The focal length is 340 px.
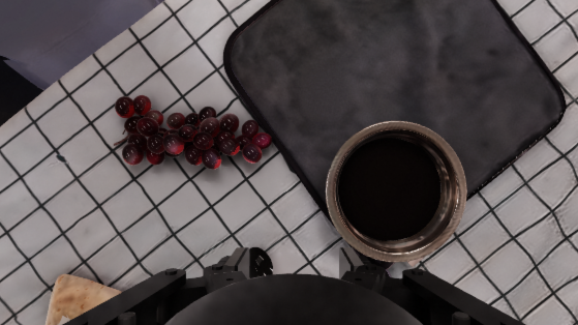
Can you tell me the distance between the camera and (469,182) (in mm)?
358

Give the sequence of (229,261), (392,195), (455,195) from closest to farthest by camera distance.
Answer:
1. (229,261)
2. (455,195)
3. (392,195)

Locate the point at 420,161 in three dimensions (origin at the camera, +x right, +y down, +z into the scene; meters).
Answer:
(0.134, -0.001, 0.345)

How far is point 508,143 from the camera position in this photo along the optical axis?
0.36m

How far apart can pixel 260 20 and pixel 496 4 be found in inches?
9.96

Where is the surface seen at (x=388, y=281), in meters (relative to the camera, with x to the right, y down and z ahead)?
(0.043, 0.052, 0.149)

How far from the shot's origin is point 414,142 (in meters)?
0.34

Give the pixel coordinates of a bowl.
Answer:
(397,202)

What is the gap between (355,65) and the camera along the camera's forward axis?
14.14 inches

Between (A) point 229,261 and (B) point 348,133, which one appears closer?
(A) point 229,261

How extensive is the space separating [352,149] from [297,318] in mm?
284

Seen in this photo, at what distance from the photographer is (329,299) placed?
5.6 cm

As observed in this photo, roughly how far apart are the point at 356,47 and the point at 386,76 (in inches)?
1.74

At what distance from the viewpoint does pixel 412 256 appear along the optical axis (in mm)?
322

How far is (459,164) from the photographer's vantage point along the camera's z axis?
0.32 meters

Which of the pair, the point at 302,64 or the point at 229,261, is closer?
the point at 229,261

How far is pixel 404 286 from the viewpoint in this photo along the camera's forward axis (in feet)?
0.47

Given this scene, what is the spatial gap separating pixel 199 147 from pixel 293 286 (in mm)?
293
